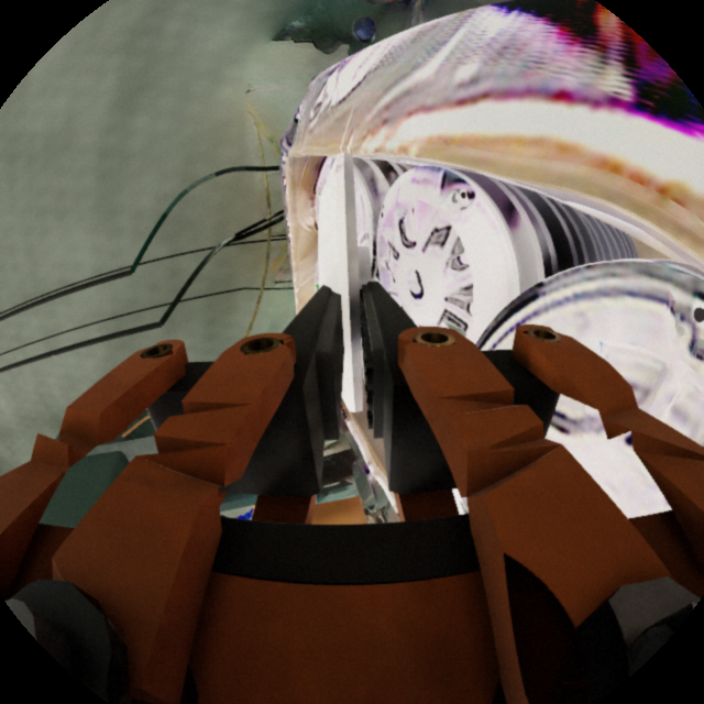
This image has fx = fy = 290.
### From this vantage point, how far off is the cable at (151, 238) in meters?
0.399

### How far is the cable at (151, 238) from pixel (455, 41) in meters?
0.514

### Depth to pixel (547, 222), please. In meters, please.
0.136

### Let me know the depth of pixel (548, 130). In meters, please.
0.047

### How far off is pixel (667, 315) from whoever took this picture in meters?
0.040

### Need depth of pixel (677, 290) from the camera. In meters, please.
0.038

